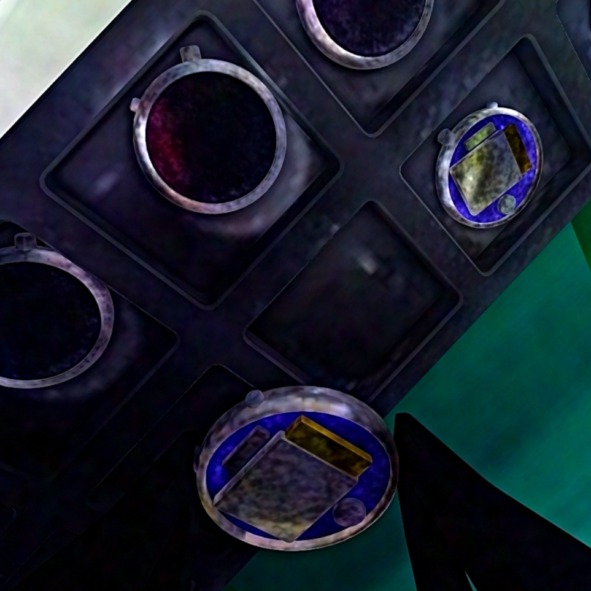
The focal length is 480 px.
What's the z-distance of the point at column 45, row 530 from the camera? 17.1cm
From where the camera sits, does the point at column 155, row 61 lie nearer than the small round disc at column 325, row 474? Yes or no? no
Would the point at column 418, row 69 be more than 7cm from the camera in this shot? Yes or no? yes
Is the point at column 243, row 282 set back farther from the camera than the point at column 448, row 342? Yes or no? no
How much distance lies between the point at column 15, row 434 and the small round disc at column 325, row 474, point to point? 11.7cm
